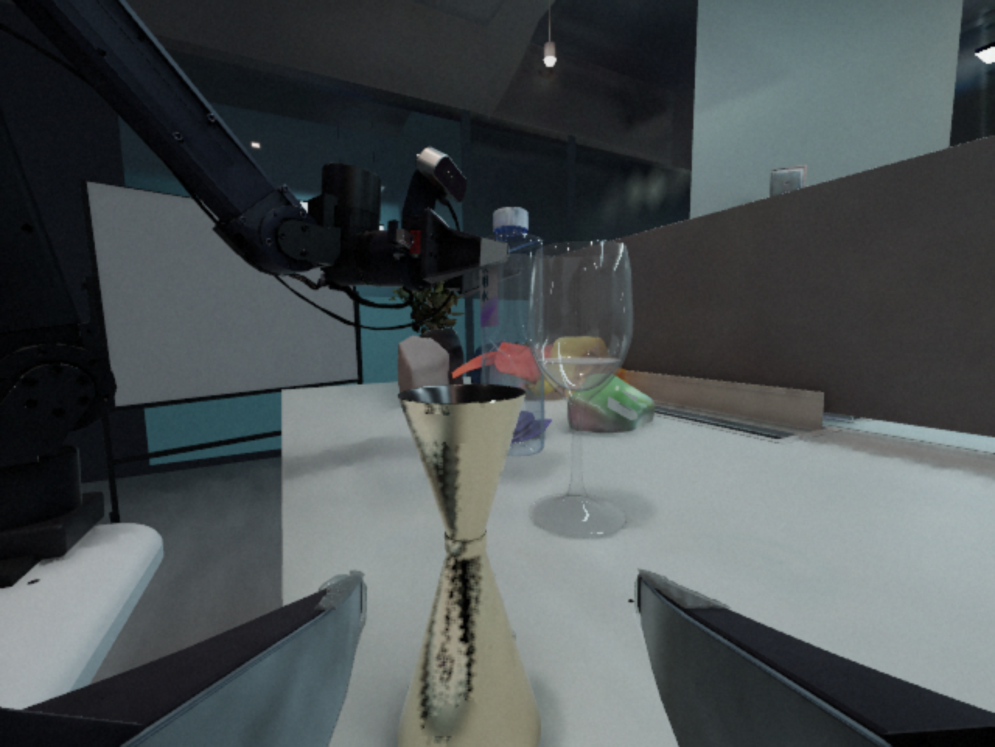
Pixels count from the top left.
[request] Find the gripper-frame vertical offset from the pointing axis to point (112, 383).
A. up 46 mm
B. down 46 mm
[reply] A.
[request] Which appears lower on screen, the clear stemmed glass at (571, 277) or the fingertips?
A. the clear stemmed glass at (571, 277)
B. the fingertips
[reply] B.
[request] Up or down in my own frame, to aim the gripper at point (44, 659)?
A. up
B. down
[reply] B.
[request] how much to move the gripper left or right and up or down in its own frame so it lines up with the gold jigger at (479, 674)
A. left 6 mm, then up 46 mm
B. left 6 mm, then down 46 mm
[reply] B.
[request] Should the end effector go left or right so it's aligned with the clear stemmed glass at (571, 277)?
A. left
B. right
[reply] B.
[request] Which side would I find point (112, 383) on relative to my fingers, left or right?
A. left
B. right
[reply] A.
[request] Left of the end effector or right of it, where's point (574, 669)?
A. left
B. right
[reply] B.
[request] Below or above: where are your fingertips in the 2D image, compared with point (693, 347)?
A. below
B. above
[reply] A.
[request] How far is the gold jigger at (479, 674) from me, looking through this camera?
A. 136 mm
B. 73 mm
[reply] A.
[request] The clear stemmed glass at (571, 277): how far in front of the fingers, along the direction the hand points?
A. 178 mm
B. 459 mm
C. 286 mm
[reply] A.
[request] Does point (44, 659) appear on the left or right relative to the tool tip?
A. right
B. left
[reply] B.
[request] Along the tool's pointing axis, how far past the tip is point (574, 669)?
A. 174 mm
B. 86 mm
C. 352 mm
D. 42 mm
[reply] B.
